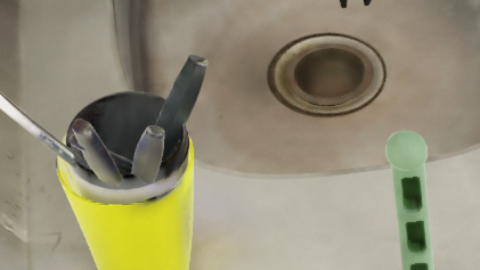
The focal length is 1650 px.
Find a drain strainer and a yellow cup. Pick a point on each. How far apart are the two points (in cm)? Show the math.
Drain strainer: pixel (314, 65), depth ≈ 131.9 cm
Yellow cup: pixel (124, 248), depth ≈ 94.9 cm
Difference across the image ≈ 15.6 cm
Depth difference = 131.9 - 94.9 = 37.0 cm
Total distance = √(difference across the image² + depth difference²) = √(15.6² + 37.0²) = 40.2 cm
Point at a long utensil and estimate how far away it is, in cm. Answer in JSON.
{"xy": [86, 139], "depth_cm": 84.0}
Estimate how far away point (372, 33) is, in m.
1.33
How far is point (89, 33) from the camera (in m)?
1.18
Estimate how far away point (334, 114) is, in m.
1.27
